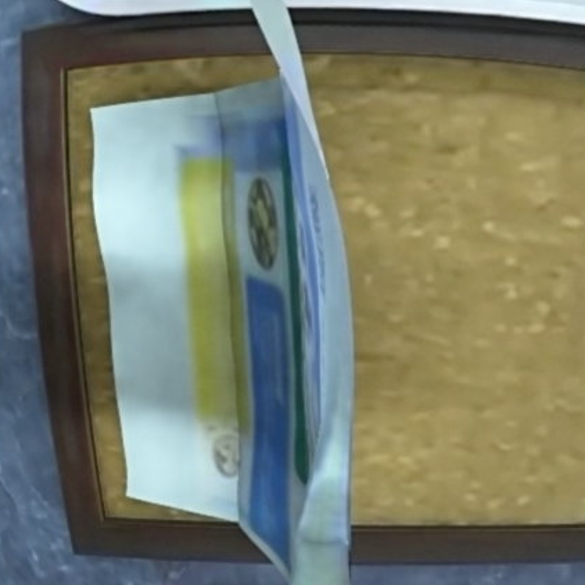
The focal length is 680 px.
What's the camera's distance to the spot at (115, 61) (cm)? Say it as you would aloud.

thirty-two centimetres

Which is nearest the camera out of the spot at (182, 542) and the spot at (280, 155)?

the spot at (280, 155)

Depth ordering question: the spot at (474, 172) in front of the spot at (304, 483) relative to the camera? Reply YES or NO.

NO

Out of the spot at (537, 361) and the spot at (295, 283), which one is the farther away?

the spot at (537, 361)

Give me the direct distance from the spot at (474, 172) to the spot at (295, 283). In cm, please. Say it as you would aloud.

thirteen centimetres

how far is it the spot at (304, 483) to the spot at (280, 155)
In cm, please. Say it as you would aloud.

thirteen centimetres

